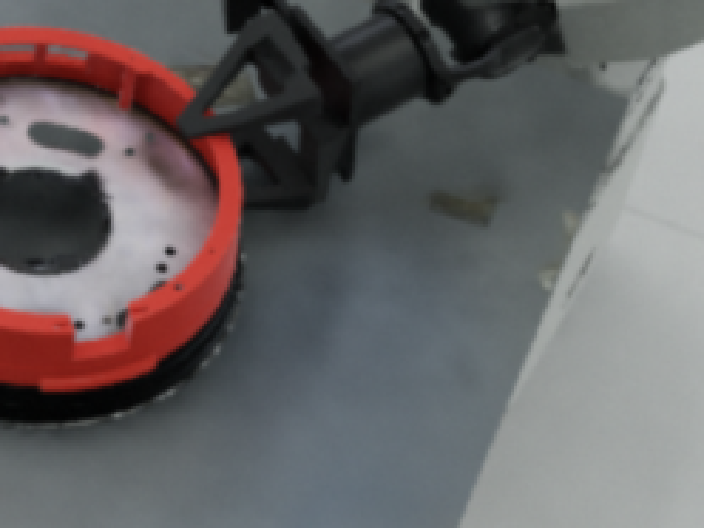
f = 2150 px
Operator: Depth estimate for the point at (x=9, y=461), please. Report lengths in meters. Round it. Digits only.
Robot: 1.2
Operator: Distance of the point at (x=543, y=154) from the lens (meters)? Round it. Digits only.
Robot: 1.4
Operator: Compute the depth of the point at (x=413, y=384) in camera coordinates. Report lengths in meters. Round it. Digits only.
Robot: 1.2
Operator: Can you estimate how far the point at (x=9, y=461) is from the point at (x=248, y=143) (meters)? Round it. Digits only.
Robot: 0.3
